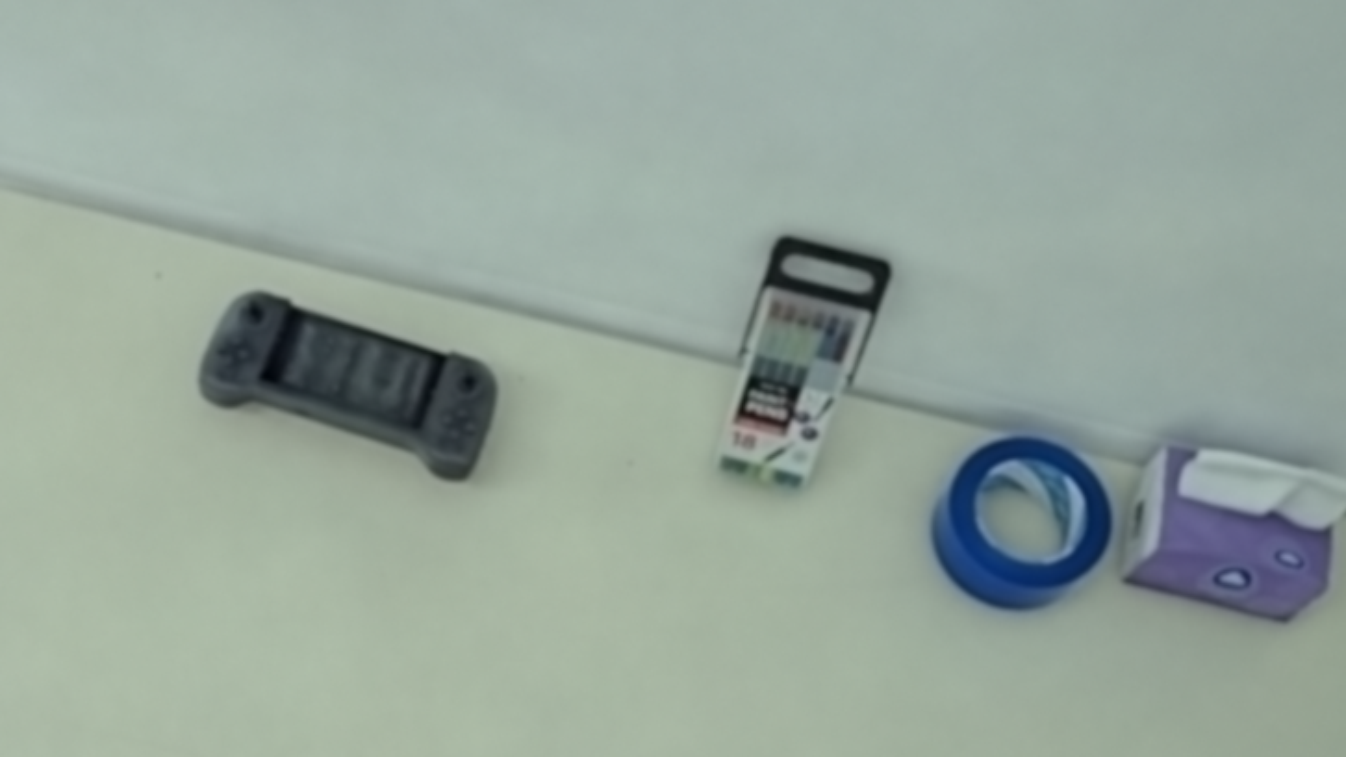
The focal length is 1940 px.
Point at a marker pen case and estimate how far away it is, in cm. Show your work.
Location: (812, 333)
Edges: (739, 346), (852, 382)
Size in the image = sqrt((852 - 739)**2 + (382 - 346)**2) = 119 px
Actual size ~ 8.5 cm
Distance = focal length * actual size / size in the image = 1940 * 8.5 / 119 = 138.6 cm
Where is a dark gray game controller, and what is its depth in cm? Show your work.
Location: (321, 362)
Edges: (209, 338), (491, 429)
Size in the image = sqrt((491 - 209)**2 + (429 - 338)**2) = 296 px
Actual size ~ 21.4 cm
Distance = focal length * actual size / size in the image = 1940 * 21.4 / 296 = 140.3 cm
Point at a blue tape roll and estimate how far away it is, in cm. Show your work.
Location: (1085, 529)
Edges: (957, 586), (1083, 460)
Size in the image = sqrt((1083 - 957)**2 + (586 - 460)**2) = 178 px
Actual size ~ 12.8 cm
Distance = focal length * actual size / size in the image = 1940 * 12.8 / 178 = 139.5 cm
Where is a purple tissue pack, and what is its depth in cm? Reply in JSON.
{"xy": [1285, 526], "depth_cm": 137.2}
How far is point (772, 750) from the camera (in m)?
1.375
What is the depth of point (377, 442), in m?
1.399
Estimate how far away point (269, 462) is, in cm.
143.6
